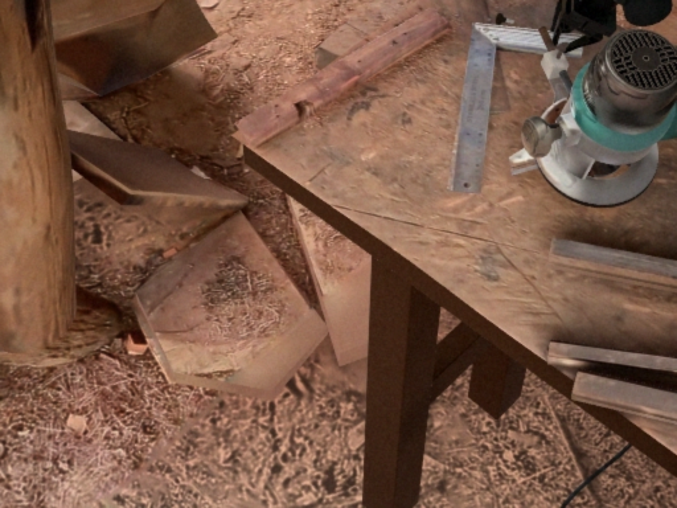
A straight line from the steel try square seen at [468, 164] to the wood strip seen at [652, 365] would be 35 centimeters long.
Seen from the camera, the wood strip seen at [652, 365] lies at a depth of 129 centimeters.
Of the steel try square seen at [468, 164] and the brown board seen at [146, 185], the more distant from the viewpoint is the brown board.
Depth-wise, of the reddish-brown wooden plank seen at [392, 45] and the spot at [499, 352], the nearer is the reddish-brown wooden plank seen at [392, 45].
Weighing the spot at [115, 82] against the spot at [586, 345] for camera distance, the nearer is the spot at [586, 345].
